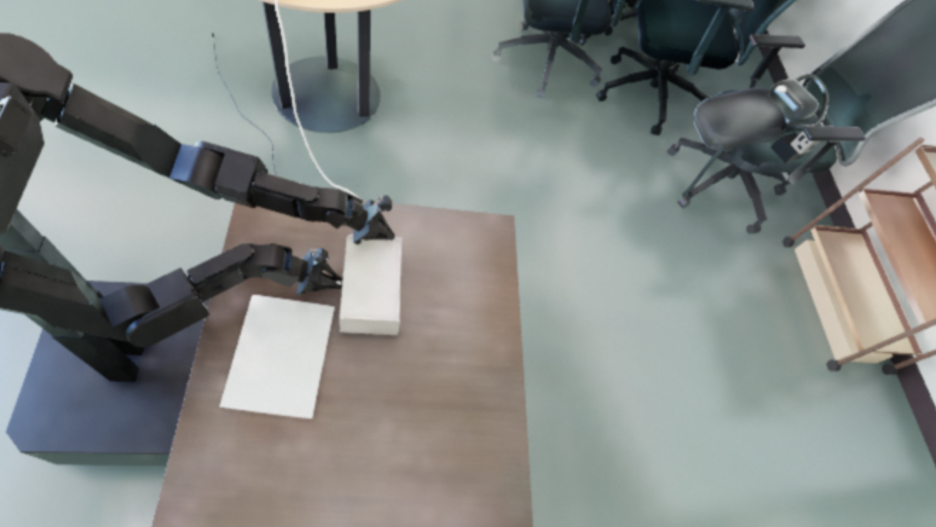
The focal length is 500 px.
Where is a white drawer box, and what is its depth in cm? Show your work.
Location: (371, 291)
Edges: (339, 284), (400, 285)
Size in the image = sqrt((400 - 339)^2 + (285 - 284)^2) = 61 px
True size ≈ 15.0 cm
Depth = focal length * true size / size in the image = 500 * 15.0 / 61 = 123.0 cm
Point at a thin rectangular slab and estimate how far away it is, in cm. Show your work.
Location: (265, 358)
Edges: (265, 413), (288, 299)
Size in the image = sqrt((288 - 265)^2 + (413 - 299)^2) = 116 px
True size ≈ 29.4 cm
Depth = focal length * true size / size in the image = 500 * 29.4 / 116 = 126.7 cm
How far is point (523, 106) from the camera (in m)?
2.78
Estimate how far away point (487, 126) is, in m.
2.68
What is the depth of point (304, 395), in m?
1.16
